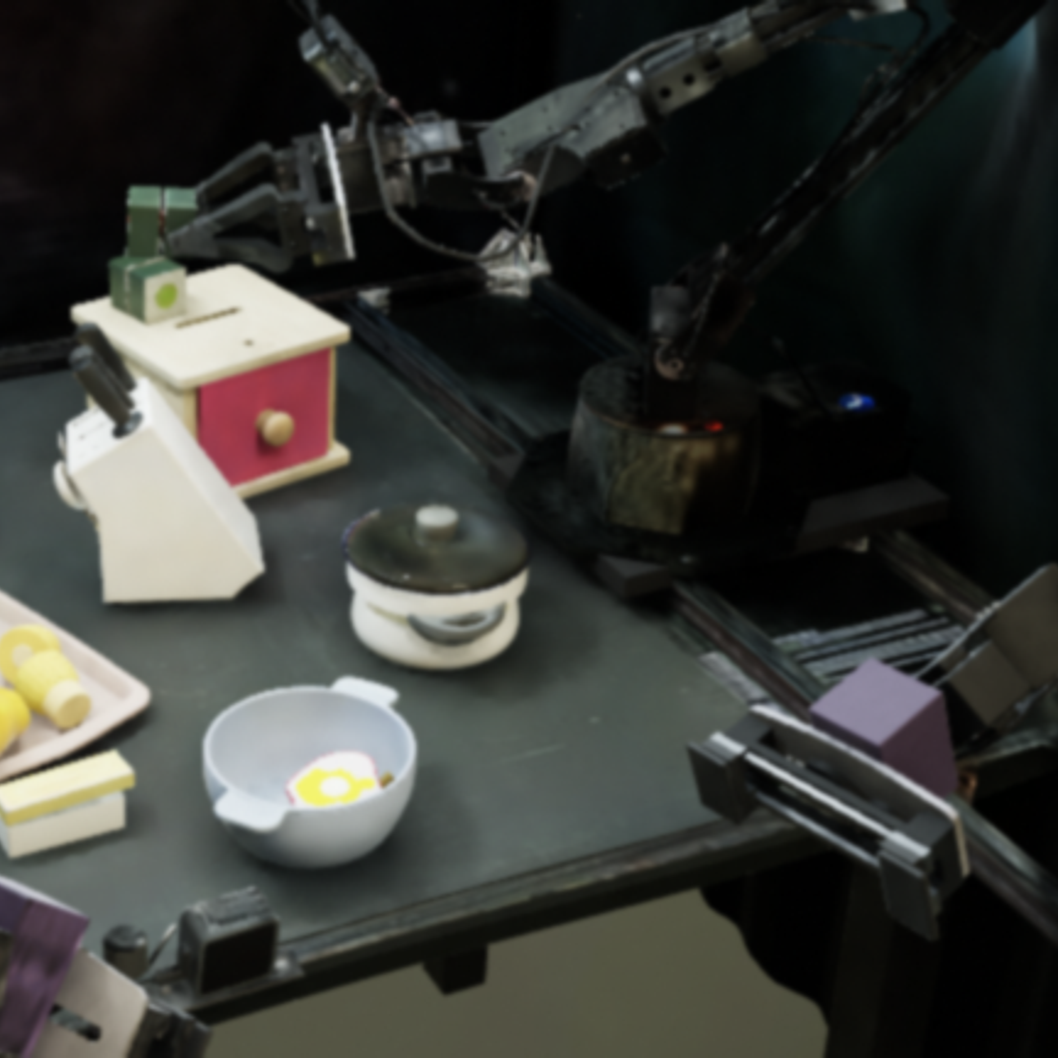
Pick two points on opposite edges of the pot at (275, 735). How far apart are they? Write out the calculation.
Actual size: about 11.7 cm
Edges: (208, 794), (416, 759)
Size in pixels = sqrt((416 - 208)^2 + (794 - 759)^2) = 211 px
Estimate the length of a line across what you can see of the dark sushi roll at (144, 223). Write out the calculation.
Actual size: about 4.8 cm
Edges: (144, 186), (144, 257)
Size in pixels = 257 - 186 = 71 px
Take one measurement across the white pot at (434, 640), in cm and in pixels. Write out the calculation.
Actual size: about 10.8 cm
Edges: (350, 614), (518, 621)
Size in pixels = sqrt((518 - 350)^2 + (621 - 614)^2) = 168 px
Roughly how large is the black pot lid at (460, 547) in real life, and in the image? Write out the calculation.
Actual size: about 12.0 cm
Edges: (343, 547), (530, 547)
Size in pixels = 530 - 343 = 187 px
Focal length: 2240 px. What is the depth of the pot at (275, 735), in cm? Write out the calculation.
Depth = focal length * actual size / size in pixels = 2240 * 11.7 / 211 = 124.2 cm
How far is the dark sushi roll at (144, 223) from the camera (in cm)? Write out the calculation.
Depth = focal length * actual size / size in pixels = 2240 * 4.8 / 71 = 151.4 cm
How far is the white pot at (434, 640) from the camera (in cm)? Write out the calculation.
Depth = focal length * actual size / size in pixels = 2240 * 10.8 / 168 = 144.0 cm
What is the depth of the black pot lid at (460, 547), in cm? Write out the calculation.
Depth = focal length * actual size / size in pixels = 2240 * 12.0 / 187 = 143.7 cm
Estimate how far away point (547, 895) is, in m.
1.235
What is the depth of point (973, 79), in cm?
154.9
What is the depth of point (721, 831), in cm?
128.7
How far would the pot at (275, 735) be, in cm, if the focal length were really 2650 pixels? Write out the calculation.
Depth = focal length * actual size / size in pixels = 2650 * 11.7 / 211 = 146.9 cm
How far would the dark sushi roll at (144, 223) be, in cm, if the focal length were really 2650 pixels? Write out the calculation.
Depth = focal length * actual size / size in pixels = 2650 * 4.8 / 71 = 179.2 cm
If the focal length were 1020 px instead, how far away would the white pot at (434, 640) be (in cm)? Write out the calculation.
Depth = focal length * actual size / size in pixels = 1020 * 10.8 / 168 = 65.6 cm
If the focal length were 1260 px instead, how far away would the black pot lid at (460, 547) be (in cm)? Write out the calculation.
Depth = focal length * actual size / size in pixels = 1260 * 12.0 / 187 = 80.9 cm
